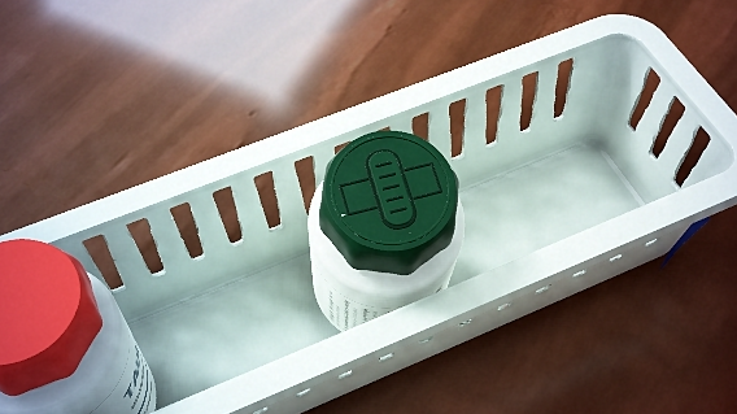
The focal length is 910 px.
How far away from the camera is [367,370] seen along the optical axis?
28.1 cm

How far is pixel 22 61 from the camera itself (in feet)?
1.252

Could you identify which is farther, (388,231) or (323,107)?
(323,107)

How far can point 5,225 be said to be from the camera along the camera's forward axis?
336 millimetres

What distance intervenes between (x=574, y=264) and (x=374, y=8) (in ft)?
0.587

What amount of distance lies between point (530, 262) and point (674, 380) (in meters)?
0.077

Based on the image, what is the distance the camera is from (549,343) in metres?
0.304

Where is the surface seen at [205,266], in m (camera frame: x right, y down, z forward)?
(-0.055, 0.020, 0.304)

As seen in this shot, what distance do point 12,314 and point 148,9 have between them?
0.208m

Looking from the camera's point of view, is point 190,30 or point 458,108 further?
point 190,30

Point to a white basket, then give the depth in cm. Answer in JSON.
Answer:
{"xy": [260, 310], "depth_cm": 31.0}

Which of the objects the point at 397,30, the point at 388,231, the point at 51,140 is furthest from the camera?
the point at 397,30

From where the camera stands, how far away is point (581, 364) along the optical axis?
0.983ft

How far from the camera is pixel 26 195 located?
343 millimetres

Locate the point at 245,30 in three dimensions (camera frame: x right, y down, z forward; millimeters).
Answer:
(-52, -75, 388)

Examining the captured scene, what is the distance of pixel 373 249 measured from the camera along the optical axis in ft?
0.763

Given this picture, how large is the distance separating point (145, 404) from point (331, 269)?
7.6 centimetres

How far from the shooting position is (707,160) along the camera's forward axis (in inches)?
11.49
